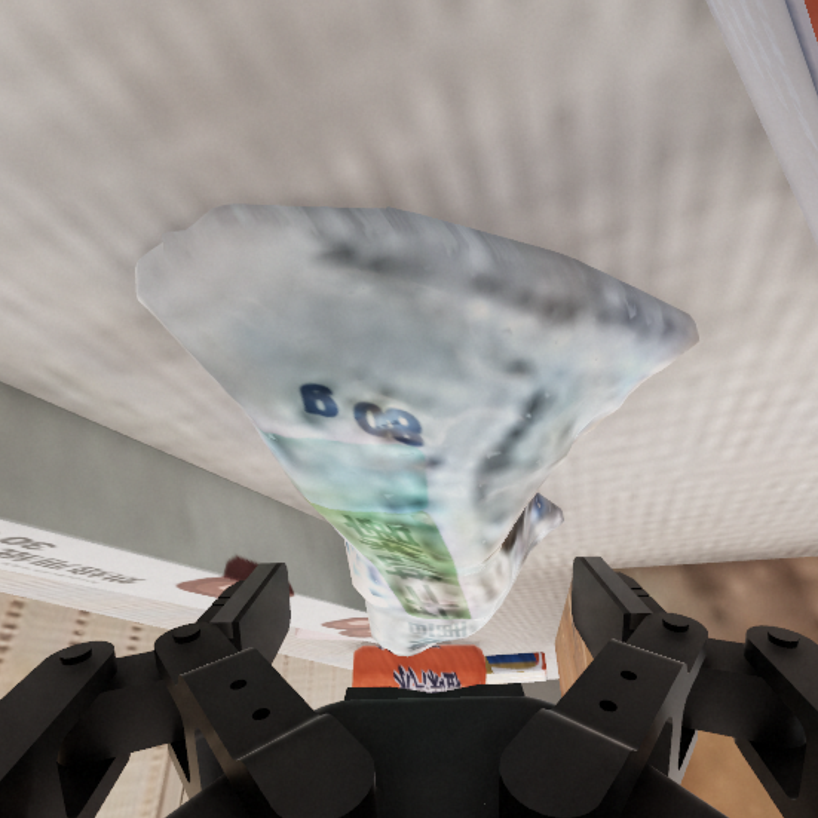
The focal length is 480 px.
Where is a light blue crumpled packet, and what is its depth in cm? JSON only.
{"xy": [434, 466], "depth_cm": 11.9}
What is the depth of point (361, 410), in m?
0.110
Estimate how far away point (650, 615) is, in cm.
10.5
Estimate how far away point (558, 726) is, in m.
0.063
